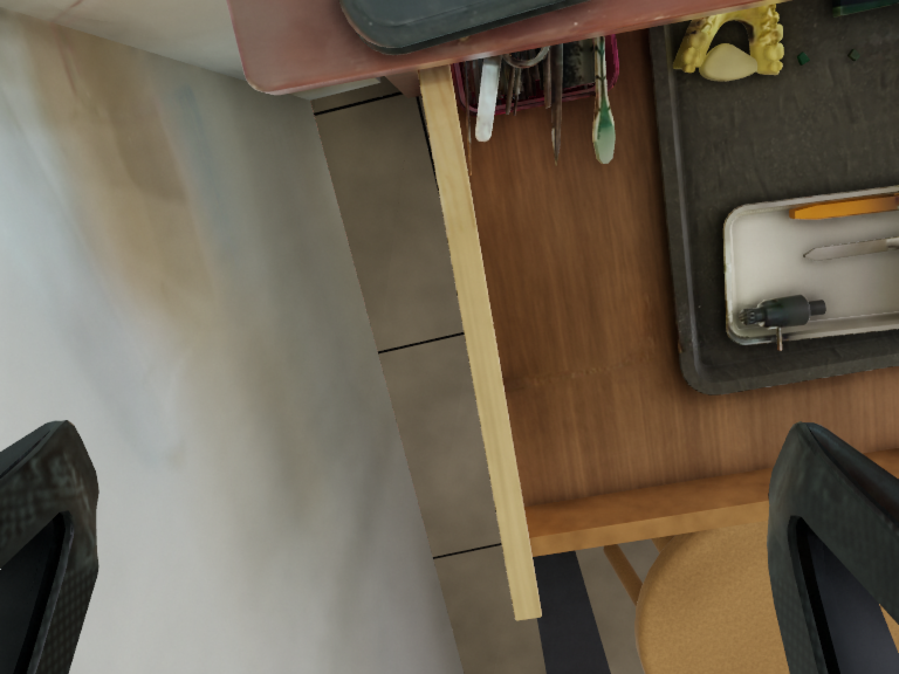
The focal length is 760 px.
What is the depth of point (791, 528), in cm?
9.9
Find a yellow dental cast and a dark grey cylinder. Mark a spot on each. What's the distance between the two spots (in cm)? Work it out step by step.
Yellow dental cast: pixel (719, 66), depth ≈ 47.1 cm
Dark grey cylinder: pixel (793, 311), depth ≈ 49.3 cm
Offset across the image ≈ 16.2 cm
Depth offset = 49.3 - 47.1 = 2.2 cm
Total distance = √(offset across the image² + depth offset²) = √(16.2² + 2.2²) = 16.3 cm
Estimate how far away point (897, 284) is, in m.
0.510
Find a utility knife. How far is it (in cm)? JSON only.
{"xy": [856, 204], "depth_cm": 48.8}
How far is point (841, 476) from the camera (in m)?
0.089
